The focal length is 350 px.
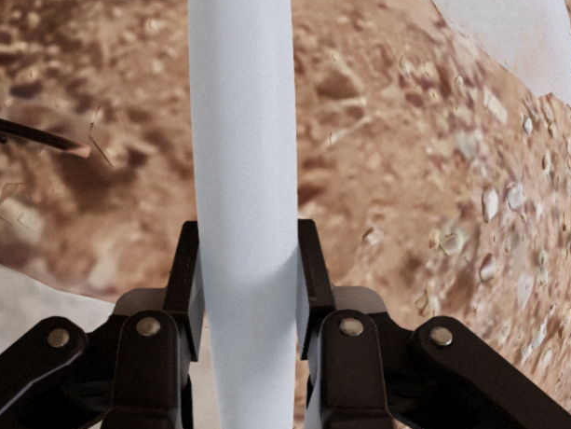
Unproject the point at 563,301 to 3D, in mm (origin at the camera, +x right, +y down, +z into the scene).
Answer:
(501, 177, 496)

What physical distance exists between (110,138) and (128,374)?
0.231 meters

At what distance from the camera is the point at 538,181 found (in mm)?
444

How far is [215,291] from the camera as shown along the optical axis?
0.296 feet

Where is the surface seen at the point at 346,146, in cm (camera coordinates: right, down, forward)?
(5.7, -6.1, 31.8)

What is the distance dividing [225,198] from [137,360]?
0.041 metres

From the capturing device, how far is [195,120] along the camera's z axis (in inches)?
3.17

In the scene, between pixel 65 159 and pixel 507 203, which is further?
pixel 507 203

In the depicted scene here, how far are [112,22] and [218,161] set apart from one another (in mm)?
245

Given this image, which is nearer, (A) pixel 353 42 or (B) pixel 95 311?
(B) pixel 95 311

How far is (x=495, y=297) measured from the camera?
402 millimetres

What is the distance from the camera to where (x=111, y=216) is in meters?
0.255

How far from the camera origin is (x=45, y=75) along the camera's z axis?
8.59 inches

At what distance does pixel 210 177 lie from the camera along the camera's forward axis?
0.081 m

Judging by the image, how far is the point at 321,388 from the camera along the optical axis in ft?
0.190

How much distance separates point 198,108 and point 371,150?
10.58 inches

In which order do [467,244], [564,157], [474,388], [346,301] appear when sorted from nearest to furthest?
[474,388] < [346,301] < [467,244] < [564,157]

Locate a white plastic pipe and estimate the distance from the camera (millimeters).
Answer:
(247, 370), 95 millimeters
